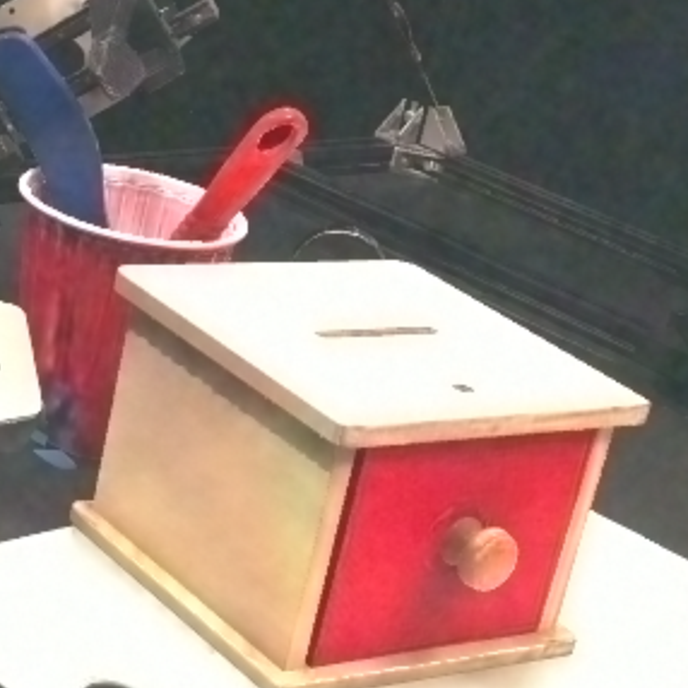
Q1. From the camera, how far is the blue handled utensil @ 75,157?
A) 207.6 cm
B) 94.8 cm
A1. B

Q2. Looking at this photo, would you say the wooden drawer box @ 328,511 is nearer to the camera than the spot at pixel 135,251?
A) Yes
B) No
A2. A

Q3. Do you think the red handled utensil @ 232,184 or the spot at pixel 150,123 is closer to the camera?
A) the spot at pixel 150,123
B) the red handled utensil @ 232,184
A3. B

